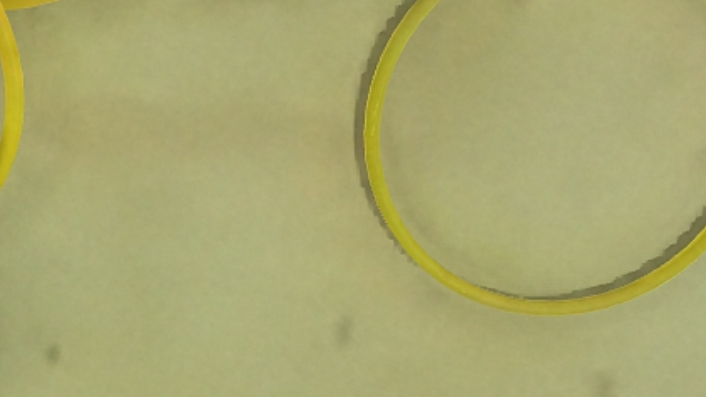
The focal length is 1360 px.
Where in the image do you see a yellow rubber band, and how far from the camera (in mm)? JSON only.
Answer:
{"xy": [399, 41], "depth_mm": 154}

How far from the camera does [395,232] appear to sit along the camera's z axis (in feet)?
0.53

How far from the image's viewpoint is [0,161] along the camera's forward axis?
0.15 metres

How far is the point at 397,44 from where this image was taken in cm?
15.4

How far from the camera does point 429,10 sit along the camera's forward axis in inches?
6.04
